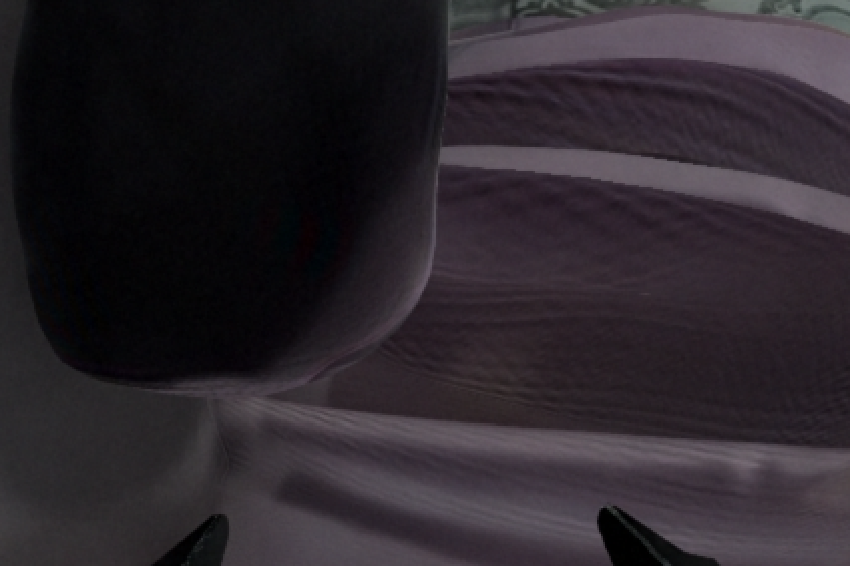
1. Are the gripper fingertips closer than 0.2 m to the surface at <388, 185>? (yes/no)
Yes
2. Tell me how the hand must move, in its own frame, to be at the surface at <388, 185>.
0.007 m left, 0.081 m up, 0.040 m forward
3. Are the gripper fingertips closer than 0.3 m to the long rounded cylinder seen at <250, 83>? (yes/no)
Yes
